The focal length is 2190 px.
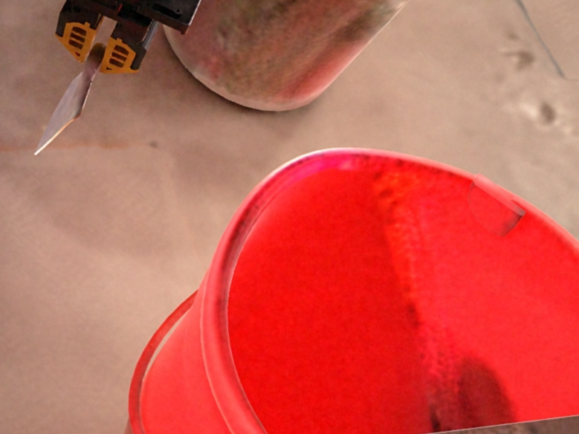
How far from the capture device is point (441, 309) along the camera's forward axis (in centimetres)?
143.7

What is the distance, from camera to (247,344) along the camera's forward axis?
146.9 cm

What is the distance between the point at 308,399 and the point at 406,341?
9.2cm

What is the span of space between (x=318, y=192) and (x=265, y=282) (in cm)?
8.4

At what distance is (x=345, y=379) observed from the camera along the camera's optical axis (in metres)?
1.492

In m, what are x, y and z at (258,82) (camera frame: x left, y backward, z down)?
(0.025, -1.725, -0.106)

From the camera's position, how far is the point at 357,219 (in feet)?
4.582

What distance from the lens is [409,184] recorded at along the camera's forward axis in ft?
4.526

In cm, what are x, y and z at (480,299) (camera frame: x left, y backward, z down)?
(-12.4, -142.1, 5.3)

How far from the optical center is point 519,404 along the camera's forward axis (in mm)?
1415

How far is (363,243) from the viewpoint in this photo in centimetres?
141.3

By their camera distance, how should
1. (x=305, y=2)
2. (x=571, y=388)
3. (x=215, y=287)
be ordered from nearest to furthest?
(x=215, y=287) < (x=571, y=388) < (x=305, y=2)

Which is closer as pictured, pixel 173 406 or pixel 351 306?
pixel 173 406

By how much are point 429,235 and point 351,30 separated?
0.310 m

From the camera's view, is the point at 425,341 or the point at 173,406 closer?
the point at 173,406

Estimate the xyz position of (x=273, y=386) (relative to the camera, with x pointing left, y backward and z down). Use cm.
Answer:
(1.1, -150.0, 11.6)

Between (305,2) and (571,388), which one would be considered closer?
(571,388)

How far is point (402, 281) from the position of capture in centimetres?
143.3

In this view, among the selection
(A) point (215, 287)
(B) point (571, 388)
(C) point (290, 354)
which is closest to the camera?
(A) point (215, 287)

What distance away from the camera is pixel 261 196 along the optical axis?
4.261 ft

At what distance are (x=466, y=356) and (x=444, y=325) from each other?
0.025 metres

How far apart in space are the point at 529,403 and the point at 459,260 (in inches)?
4.01

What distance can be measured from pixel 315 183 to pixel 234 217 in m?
0.082
